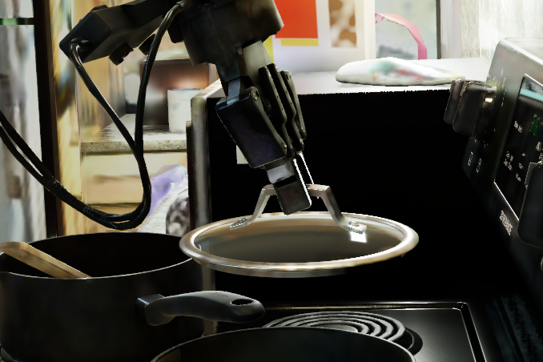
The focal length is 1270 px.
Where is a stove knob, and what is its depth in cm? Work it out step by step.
Position in the image: (470, 121)
Edge pixels: (467, 136), (481, 83)
Size in the image = √((481 − 467)² + (136 − 83)²) = 55 px
Actual size ≈ 5.2 cm
Distance from the camera = focal length × actual size / size in the image = 1270 × 5.2 / 55 = 120.1 cm
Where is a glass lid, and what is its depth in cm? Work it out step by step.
Position in the image: (251, 248)
Edge pixels: (191, 231), (414, 231)
Size in the image = 414 − 191 = 223 px
Actual size ≈ 16.9 cm
Distance from the camera = focal length × actual size / size in the image = 1270 × 16.9 / 223 = 96.2 cm
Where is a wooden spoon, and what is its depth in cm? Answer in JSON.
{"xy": [42, 261], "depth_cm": 110.8}
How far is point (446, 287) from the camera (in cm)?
146.0
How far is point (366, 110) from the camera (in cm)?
142.8
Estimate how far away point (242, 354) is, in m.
0.907
